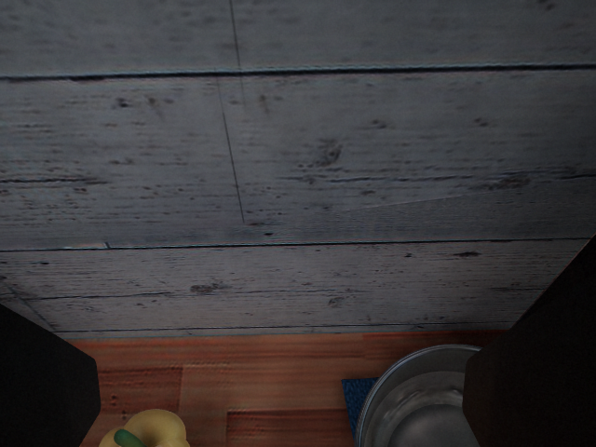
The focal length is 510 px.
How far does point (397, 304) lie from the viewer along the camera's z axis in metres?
0.32

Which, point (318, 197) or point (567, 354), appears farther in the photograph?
point (318, 197)

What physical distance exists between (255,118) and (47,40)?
0.07 meters

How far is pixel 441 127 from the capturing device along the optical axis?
0.603 feet

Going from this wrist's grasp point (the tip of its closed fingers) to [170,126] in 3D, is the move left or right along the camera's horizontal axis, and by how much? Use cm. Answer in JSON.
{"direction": "left", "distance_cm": 4.1}

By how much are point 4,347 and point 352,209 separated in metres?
0.17

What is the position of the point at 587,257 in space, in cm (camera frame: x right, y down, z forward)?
(14.4, 1.7, 25.6)

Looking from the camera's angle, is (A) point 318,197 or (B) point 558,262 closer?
(A) point 318,197

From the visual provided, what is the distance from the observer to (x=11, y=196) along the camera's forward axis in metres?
0.21

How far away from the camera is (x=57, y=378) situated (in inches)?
3.38

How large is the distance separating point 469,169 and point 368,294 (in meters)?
0.12

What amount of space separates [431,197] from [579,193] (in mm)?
63

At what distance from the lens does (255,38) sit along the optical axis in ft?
0.49

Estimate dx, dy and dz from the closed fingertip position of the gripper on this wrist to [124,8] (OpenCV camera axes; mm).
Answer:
(-45, -91, 39)

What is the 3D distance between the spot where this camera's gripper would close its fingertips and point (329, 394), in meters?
0.24

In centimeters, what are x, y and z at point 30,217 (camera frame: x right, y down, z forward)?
(-11.8, -0.3, 22.8)

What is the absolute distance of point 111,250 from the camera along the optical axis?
0.25 meters

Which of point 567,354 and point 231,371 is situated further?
point 231,371

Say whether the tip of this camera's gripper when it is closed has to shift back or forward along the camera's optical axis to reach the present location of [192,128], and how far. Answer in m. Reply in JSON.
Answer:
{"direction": "forward", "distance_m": 0.079}

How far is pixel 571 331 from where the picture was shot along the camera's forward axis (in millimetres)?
65

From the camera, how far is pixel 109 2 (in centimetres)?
14.0

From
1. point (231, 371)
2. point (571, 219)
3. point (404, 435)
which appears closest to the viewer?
point (571, 219)

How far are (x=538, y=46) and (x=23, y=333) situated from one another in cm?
15.4

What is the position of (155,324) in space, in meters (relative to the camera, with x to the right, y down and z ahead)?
(-0.092, 0.066, 0.334)

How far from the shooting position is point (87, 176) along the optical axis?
0.669 feet

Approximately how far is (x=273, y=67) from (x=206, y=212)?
0.283 feet

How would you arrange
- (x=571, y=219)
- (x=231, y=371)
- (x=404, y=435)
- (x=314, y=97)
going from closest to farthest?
1. (x=314, y=97)
2. (x=571, y=219)
3. (x=404, y=435)
4. (x=231, y=371)
